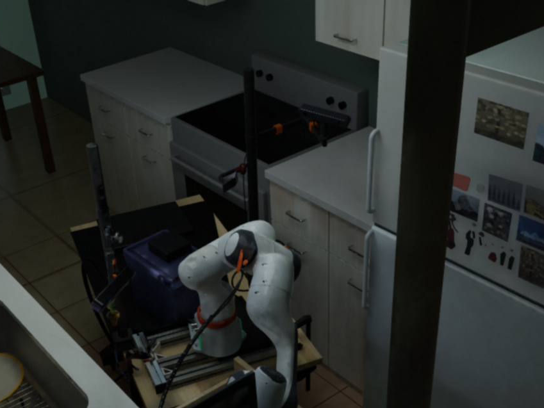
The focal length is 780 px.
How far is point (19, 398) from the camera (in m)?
2.598
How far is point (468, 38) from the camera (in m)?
0.977
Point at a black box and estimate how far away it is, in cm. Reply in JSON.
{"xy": [170, 244], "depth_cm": 271.3}
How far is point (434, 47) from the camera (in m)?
1.007
